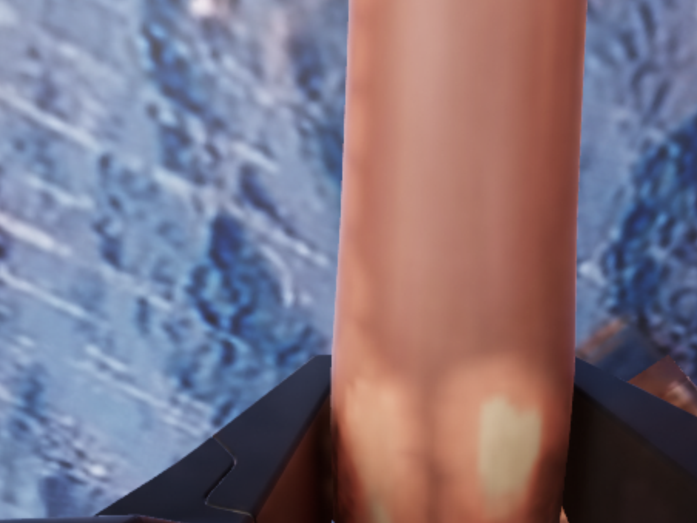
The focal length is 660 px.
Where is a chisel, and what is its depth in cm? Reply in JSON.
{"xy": [430, 68], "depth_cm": 6.7}
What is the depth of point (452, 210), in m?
0.07
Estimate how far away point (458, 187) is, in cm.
6.9
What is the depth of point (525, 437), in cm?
7.8
